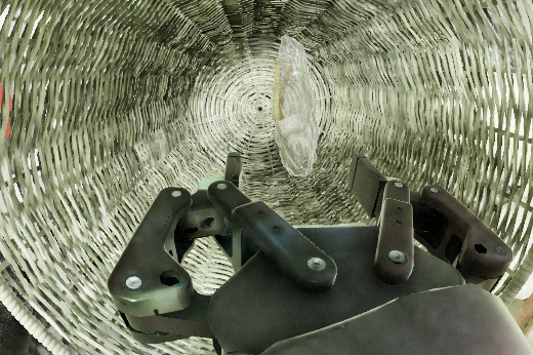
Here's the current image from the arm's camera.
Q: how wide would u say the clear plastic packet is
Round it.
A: 5cm.
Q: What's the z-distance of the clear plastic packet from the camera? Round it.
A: 30cm.
